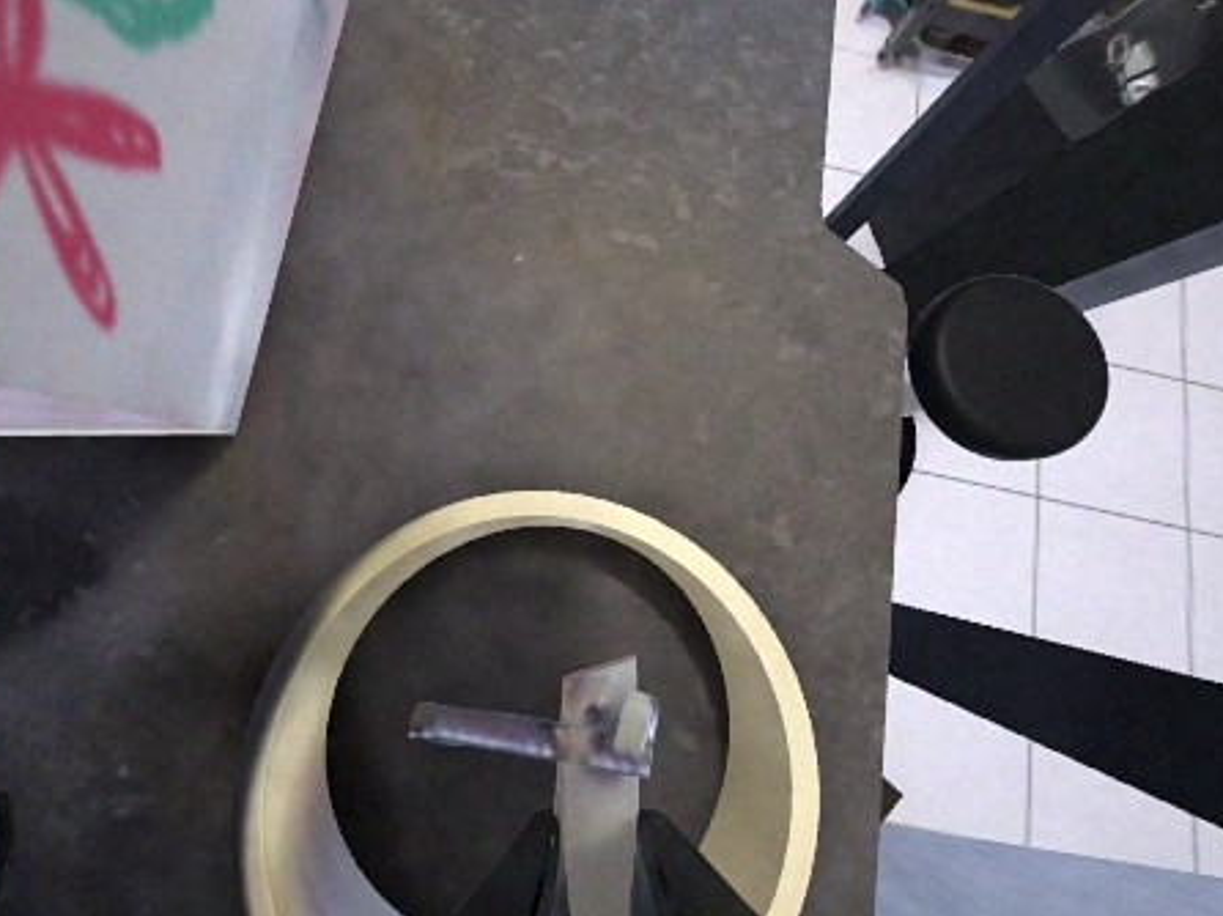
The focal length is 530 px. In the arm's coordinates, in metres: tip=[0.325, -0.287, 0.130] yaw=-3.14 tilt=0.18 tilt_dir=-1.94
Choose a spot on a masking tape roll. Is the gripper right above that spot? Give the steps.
Masking tape roll: at (771, 813)
Going straight down, the gripper lands at: (577, 745)
Offset right in the picture ≈ 0.033 m
Offset up in the picture ≈ -0.004 m
Picture right, in the arm's axes = (cos(yaw), sin(yaw)) = (cos(-3.14), sin(-3.14)) = (-1.000, -0.002)
Picture up, in the arm's axes = (-sin(yaw), cos(yaw)) = (0.002, -1.000)
Move = offset right × picture right + offset up × picture up = 0.033 × (-1.000, -0.002) + (-0.004) × (0.002, -1.000) = (-0.033, 0.004) m
Goal = tip + move = (0.325, -0.287) + (-0.033, 0.004) = (0.292, -0.283) m
Length of the move = √((-0.033)² + 0.004²) = 0.033 m
Lined up (within 0.02 m)? 0.033 ≥ 0.02, so no
